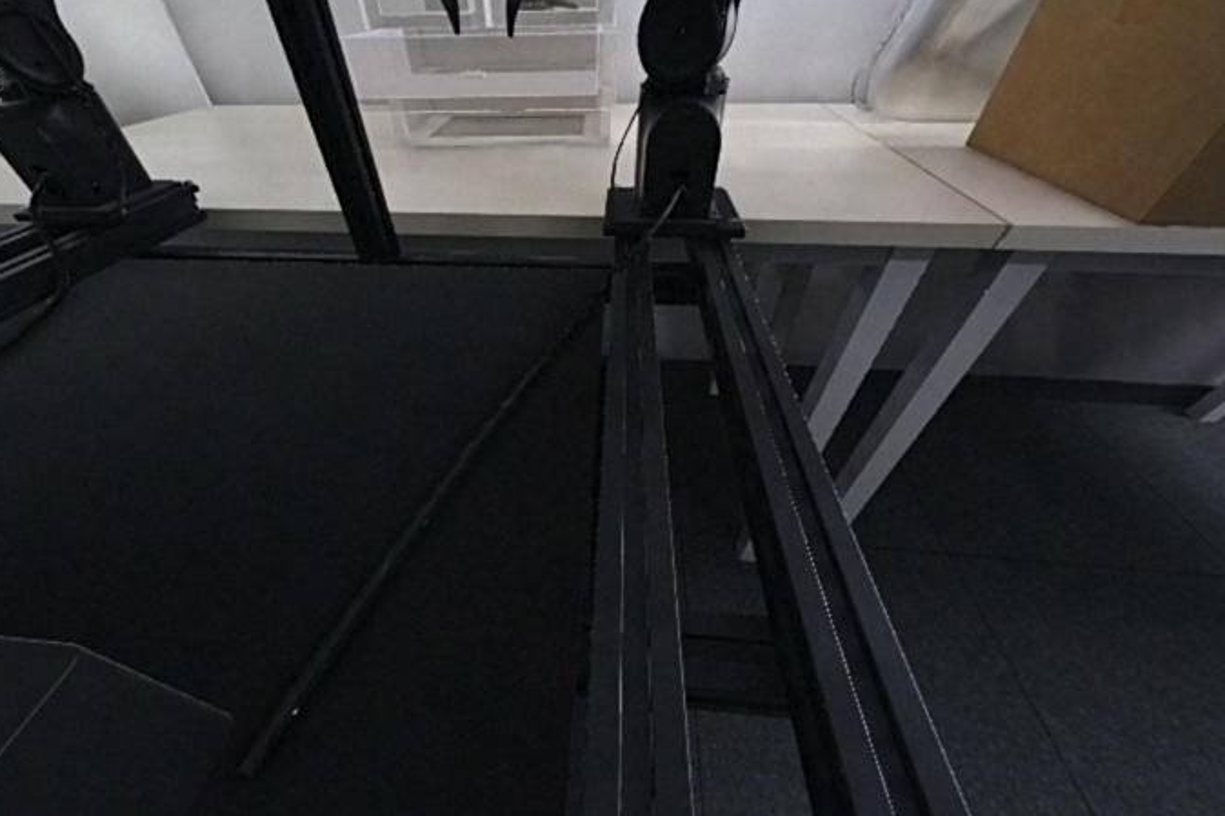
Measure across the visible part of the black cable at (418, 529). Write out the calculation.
Physical span ≈ 28.2 cm
Endpoints: (240, 771), (574, 318)
Span in pixels = √((574 - 240)² + (771 - 318)²) = 563 px
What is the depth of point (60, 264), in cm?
38.8
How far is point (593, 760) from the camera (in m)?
0.125
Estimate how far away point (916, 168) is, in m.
0.591
